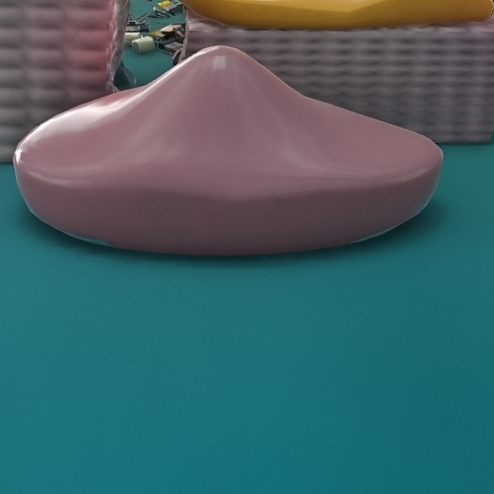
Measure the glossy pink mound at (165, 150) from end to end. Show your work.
Actual size: about 37.0 cm
Opposite edges: (16, 150), (441, 150)
Size in pixels = 441 - 16 = 425 px
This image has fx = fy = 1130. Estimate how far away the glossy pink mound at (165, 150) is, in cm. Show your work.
Depth = focal length * actual size / size in pixels = 1130 * 37.0 / 425 = 98.4 cm
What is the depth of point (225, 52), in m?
0.958
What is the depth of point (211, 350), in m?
0.835
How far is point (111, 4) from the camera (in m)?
1.066
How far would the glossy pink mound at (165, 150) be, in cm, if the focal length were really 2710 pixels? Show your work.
Depth = focal length * actual size / size in pixels = 2710 * 37.0 / 425 = 235.9 cm
